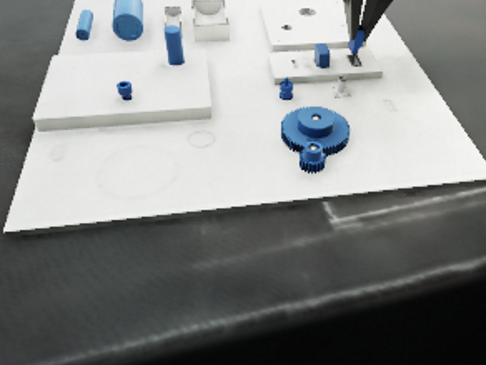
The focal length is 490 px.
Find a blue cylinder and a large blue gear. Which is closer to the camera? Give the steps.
Blue cylinder: at (175, 47), depth ≈ 47.8 cm
Large blue gear: at (327, 135), depth ≈ 42.9 cm
Depths: 42.9 < 47.8
Closer: large blue gear
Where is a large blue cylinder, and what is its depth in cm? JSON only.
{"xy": [130, 25], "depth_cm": 53.6}
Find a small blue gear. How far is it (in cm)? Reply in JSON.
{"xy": [315, 162], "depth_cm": 40.3}
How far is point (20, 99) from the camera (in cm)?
46.8
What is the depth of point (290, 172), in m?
0.41
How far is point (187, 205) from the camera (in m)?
0.37
